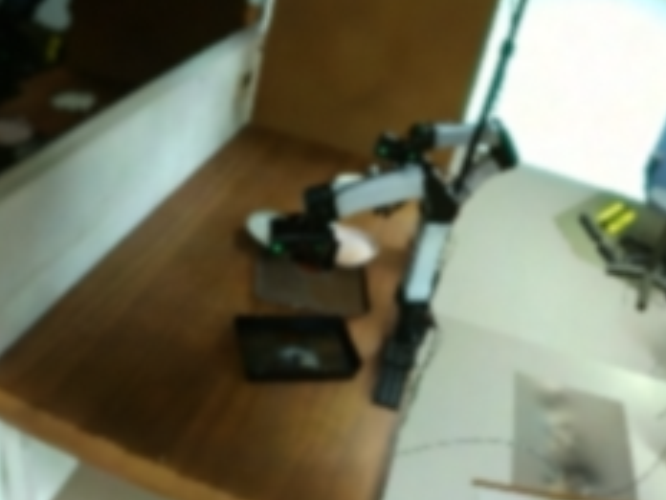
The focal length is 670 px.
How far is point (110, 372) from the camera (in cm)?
131.3
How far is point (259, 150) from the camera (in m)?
2.367
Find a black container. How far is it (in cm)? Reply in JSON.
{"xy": [308, 352], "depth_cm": 146.9}
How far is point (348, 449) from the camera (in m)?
1.234
